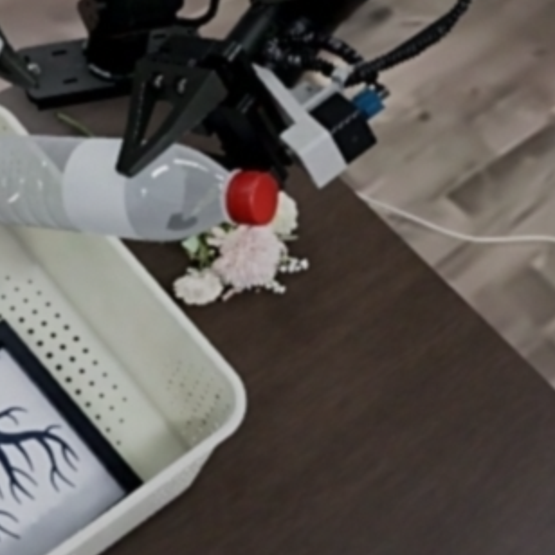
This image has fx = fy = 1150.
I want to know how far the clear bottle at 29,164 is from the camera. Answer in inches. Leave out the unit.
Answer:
28.7
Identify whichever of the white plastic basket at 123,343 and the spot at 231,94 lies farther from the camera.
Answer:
white plastic basket at 123,343
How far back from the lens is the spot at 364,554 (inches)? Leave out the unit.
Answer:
38.3
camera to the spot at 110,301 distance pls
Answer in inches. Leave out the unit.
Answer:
37.7
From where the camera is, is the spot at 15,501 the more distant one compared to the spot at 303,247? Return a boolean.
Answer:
False
